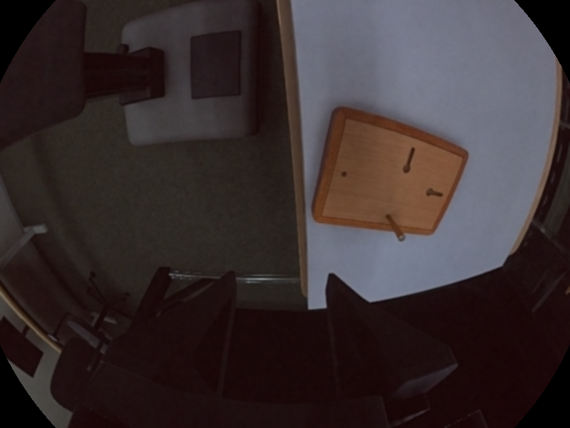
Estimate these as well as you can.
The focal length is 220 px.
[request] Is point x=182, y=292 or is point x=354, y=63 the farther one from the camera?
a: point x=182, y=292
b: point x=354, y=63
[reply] a
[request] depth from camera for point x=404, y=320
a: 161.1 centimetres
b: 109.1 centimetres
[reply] b
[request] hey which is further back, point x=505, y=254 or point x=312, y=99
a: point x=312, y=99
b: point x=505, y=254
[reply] b
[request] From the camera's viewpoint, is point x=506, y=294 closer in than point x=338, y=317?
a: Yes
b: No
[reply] b
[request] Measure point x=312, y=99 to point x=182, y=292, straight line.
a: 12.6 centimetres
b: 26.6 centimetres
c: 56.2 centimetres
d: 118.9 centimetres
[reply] d
